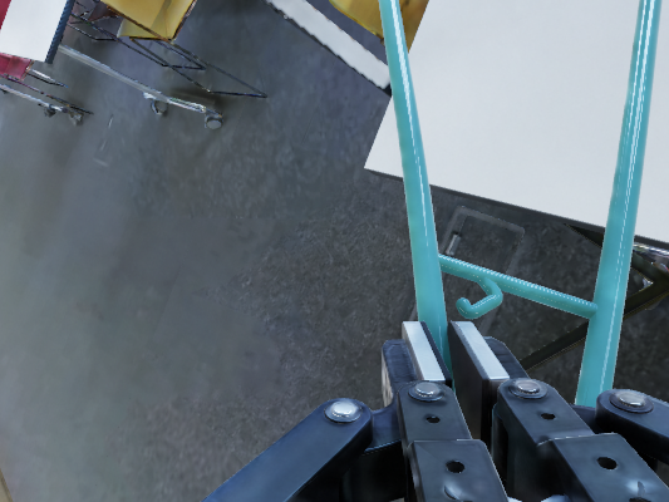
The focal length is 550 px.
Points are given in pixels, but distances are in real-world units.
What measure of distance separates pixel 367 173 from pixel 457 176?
1.112m

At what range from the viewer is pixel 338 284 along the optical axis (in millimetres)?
1659

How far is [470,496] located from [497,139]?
52.8 cm

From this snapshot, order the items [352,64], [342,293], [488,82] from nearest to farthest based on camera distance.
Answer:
[488,82]
[352,64]
[342,293]

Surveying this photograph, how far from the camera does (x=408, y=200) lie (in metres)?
0.183

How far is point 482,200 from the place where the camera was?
57.3cm

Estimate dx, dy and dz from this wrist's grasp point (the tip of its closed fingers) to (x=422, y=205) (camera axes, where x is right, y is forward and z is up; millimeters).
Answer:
(-1, 16, 44)

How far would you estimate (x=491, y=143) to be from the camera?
569 mm

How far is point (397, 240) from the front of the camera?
1.552 metres

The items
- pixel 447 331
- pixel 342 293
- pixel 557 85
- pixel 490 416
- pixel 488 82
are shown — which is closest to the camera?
pixel 490 416

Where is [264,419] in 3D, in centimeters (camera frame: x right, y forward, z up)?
(-22.2, 173.0, -53.3)

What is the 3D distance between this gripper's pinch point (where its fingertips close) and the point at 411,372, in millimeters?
28

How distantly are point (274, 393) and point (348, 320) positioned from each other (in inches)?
14.20

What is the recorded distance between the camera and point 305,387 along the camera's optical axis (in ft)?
5.406

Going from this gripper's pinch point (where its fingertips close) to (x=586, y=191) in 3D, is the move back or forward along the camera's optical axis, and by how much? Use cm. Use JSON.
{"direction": "forward", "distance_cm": 33.1}

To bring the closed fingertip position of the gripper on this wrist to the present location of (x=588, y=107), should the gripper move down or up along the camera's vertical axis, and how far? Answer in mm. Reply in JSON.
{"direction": "up", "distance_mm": 160}

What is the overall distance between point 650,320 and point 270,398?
3.570 feet

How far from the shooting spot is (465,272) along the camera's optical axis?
0.559 ft

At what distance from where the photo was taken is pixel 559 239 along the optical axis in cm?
125.4

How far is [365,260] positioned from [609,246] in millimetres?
1435

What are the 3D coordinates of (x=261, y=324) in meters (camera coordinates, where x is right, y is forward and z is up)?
(-0.245, 1.843, -0.247)

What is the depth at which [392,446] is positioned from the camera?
109mm

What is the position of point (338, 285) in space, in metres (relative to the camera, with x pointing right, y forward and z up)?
(0.011, 1.657, -0.104)

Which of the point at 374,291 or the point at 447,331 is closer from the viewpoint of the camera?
the point at 447,331

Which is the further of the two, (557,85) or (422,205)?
(557,85)

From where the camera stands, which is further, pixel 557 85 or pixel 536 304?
pixel 536 304

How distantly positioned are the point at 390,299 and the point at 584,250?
510 millimetres
